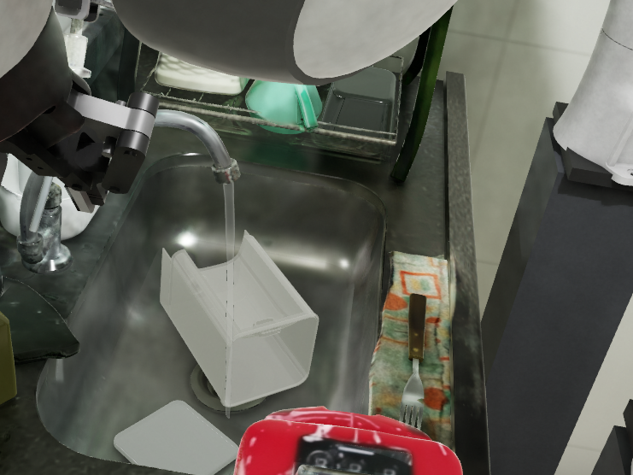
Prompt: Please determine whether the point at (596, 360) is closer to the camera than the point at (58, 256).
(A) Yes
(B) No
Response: B

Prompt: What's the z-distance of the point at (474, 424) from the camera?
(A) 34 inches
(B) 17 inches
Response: A

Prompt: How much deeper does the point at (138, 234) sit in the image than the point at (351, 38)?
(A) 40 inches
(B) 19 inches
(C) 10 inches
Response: A

